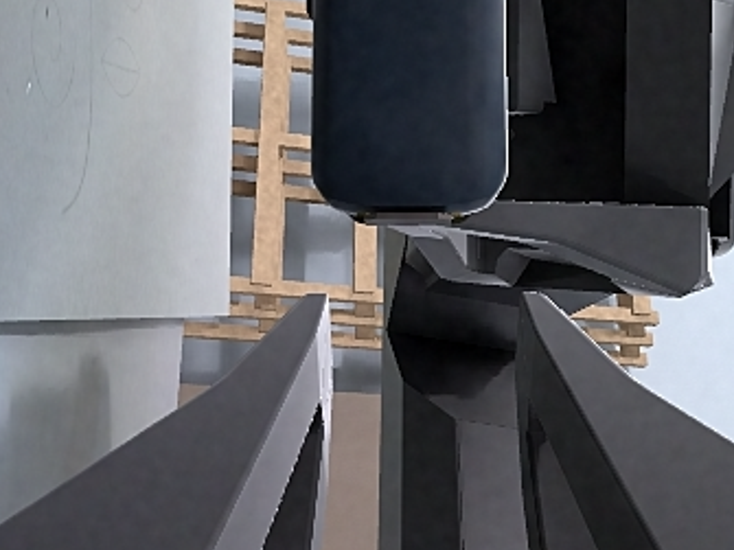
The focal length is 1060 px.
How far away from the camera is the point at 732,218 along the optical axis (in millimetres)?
255

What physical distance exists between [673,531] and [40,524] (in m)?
0.044

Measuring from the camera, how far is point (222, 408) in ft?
0.321

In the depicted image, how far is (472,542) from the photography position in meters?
0.446

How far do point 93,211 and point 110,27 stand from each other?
0.389 feet

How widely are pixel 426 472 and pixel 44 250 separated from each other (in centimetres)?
22.1

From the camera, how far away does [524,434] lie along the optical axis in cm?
13.1

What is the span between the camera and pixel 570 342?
0.114m

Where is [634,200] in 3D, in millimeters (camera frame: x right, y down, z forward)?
(63, -17, 245)

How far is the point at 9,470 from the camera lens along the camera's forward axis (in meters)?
0.525

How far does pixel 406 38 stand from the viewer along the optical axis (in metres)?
0.159

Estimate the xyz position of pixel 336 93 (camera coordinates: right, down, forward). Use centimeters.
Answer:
(-0.4, -2.8, 16.1)

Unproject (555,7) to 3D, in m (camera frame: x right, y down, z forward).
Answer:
(0.050, -0.070, 0.274)

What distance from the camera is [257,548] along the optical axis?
0.295 feet

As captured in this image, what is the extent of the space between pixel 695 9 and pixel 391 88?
0.346 ft

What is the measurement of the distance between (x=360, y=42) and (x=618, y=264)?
86 mm

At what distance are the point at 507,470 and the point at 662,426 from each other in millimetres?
393

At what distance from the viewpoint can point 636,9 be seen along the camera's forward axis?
0.786 ft
